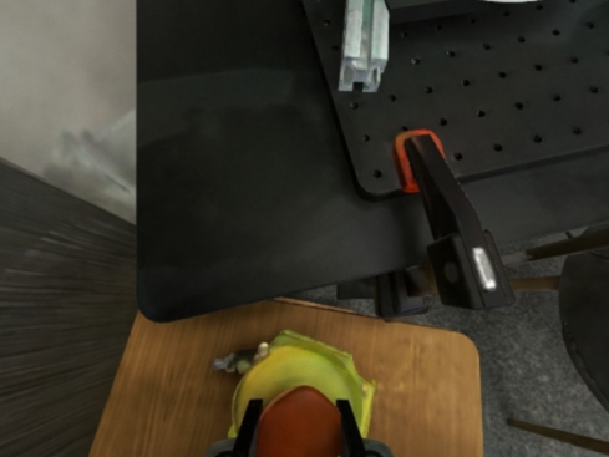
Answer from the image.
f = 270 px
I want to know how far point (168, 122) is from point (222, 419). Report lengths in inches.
About 9.5 inches.
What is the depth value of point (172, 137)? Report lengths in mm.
The camera is 186 millimetres from point (172, 137).
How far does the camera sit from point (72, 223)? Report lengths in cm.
The camera is 35.2 centimetres from point (72, 223).
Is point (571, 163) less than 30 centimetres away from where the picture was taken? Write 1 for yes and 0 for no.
1
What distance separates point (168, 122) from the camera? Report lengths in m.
Close to 0.190 metres.
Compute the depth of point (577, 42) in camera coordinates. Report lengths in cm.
The depth is 18.8 centimetres.
